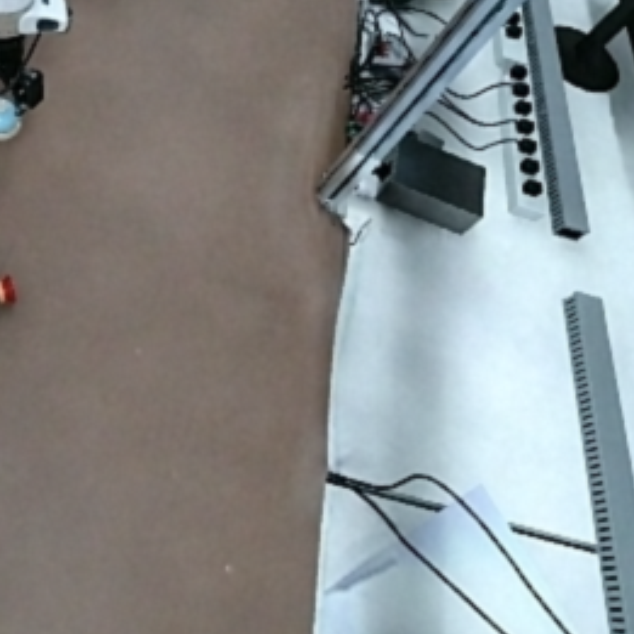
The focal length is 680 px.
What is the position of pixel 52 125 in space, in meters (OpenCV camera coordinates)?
(-0.430, -0.314, 1.017)

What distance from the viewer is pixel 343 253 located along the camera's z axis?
3.729 ft

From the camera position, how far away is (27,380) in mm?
870

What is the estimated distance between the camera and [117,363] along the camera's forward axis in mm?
930

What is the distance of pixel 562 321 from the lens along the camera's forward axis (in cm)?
129.5

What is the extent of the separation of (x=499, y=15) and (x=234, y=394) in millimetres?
593

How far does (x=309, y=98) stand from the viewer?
4.095ft

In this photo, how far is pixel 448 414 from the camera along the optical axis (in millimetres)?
1129

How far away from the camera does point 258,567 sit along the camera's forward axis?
0.919 m

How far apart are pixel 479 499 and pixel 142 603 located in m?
0.505

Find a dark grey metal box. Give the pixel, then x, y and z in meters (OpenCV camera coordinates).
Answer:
(453, 178), at (0.226, -0.253, 1.237)

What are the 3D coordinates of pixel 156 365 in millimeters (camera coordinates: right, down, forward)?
(-229, 62, 952)

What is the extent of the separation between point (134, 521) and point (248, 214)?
0.496 m

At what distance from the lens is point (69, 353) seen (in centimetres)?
90.5

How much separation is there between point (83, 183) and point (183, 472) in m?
0.455
